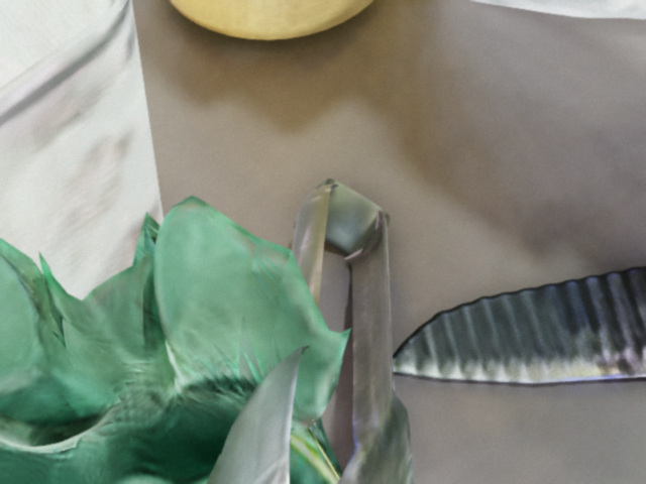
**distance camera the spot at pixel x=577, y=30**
73.8 cm

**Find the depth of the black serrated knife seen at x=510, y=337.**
65.6 cm

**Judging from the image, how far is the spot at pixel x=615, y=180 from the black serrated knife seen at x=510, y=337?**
7.0 cm

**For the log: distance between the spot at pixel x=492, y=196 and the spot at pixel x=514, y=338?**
5.7 cm

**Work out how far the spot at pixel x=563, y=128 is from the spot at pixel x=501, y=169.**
2.6 cm

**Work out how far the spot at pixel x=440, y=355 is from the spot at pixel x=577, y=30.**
13.9 cm

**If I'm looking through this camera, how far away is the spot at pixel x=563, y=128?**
71.1 cm

